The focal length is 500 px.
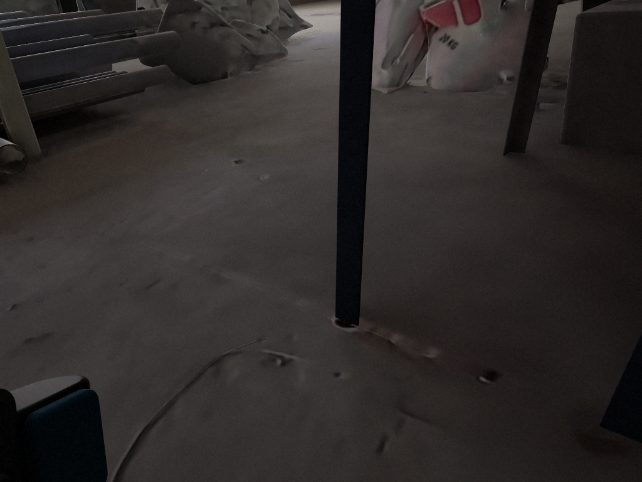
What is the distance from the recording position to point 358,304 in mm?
845

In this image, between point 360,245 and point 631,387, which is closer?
point 631,387

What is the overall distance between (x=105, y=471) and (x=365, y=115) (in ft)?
2.020

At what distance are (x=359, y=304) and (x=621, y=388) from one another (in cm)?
39.3

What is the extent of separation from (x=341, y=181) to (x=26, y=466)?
67.8cm

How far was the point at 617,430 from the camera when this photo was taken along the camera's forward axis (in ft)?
2.048

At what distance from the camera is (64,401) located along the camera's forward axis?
0.323ft

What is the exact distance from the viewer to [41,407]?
0.314ft

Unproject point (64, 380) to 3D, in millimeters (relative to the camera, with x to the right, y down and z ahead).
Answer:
(-57, 31, 110)

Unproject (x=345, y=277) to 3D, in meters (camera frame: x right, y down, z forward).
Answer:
(0.042, 0.061, 0.836)

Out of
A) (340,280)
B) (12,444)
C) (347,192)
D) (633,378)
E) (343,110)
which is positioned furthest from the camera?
(340,280)

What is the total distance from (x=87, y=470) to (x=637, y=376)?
642 mm

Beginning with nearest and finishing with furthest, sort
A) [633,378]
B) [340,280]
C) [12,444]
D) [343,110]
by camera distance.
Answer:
[12,444], [633,378], [343,110], [340,280]

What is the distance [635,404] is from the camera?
0.594 metres

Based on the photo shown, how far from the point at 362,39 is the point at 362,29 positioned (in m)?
0.013

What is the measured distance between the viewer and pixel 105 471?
10.7 centimetres

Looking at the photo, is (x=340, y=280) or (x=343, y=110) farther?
(x=340, y=280)

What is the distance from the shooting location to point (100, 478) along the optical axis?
105mm

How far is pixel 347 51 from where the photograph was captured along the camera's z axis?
0.648m

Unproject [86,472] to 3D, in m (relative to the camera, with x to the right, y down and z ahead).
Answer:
(-0.048, 0.047, 0.101)

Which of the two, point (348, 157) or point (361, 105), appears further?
point (348, 157)

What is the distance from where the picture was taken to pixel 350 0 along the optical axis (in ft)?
2.016

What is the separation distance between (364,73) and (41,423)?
2.028 feet
